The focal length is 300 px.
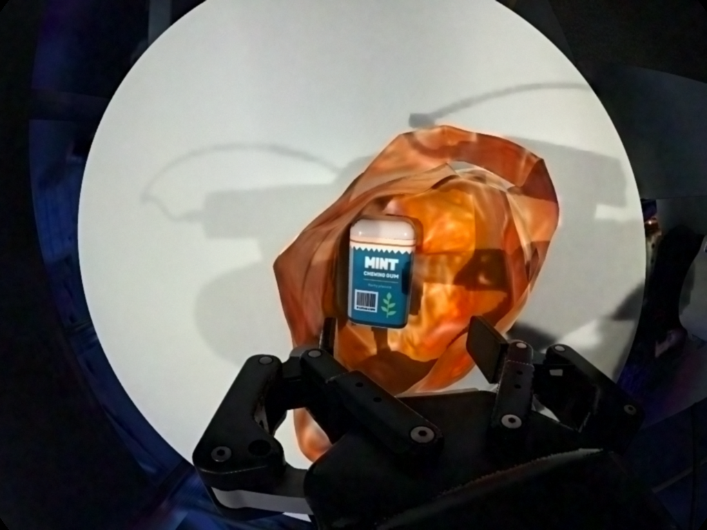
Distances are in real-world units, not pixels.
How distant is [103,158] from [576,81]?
657 mm

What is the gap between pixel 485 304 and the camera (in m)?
0.27

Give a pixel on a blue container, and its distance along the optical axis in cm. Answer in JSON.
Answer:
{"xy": [369, 241], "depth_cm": 24.2}

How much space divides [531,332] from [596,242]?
0.394 ft

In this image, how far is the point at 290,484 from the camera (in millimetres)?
60

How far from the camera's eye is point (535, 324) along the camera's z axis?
10.72 inches

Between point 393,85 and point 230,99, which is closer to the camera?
point 393,85

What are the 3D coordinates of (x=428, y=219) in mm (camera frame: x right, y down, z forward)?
(66, -40, 255)

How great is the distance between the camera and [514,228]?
0.23m

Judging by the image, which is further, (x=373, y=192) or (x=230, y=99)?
(x=230, y=99)

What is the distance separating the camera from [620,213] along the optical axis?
0.22 m

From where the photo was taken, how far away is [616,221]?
22.6 centimetres

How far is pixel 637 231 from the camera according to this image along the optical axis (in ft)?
0.72

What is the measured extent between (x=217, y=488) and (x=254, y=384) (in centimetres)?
3.9

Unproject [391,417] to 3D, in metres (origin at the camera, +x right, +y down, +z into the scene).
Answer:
(0.010, 0.040, 0.071)

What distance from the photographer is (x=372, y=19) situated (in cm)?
23.5

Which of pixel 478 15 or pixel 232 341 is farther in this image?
pixel 232 341

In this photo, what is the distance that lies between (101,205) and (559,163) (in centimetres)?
64.1
